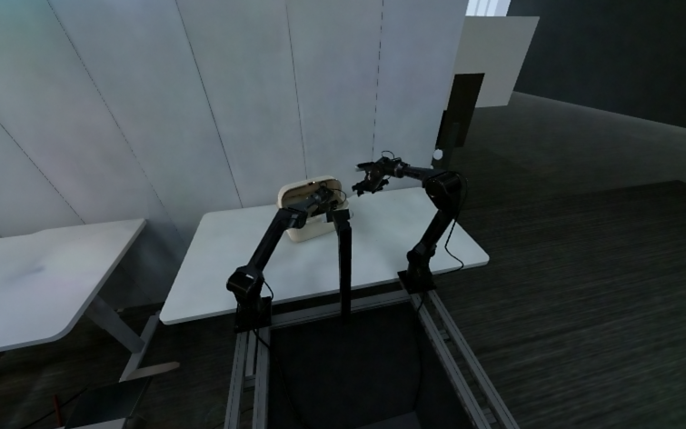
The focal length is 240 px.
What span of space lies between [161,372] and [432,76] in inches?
72.28

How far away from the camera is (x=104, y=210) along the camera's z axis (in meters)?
1.302

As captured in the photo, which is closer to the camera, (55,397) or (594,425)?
(594,425)

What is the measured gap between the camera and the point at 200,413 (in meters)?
1.256

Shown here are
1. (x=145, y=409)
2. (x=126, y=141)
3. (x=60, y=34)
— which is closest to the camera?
(x=60, y=34)

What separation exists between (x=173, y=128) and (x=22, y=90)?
0.506 metres

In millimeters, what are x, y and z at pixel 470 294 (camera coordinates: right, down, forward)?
(977, 609, 1812)

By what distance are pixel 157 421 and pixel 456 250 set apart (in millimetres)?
1748

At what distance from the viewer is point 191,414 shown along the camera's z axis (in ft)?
4.104

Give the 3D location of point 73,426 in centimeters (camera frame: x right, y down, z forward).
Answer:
(-95.6, 75.3, 85.3)

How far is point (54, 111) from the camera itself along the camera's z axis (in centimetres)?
101.6

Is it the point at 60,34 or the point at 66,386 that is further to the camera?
the point at 66,386

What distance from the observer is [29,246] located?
1.191m

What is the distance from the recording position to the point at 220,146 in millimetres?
1225

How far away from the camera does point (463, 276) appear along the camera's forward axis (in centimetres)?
194.4

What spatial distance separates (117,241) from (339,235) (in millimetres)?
1296

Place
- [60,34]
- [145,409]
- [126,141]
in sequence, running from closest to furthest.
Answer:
[60,34] < [126,141] < [145,409]

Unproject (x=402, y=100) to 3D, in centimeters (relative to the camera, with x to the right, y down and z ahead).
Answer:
(31.7, -60.7, 126.8)

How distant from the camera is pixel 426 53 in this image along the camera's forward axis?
3.798 ft

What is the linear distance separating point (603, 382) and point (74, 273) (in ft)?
9.042

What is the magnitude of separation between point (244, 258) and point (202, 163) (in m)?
0.565

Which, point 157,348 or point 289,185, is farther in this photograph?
point 157,348

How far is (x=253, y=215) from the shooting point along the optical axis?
4.571 feet
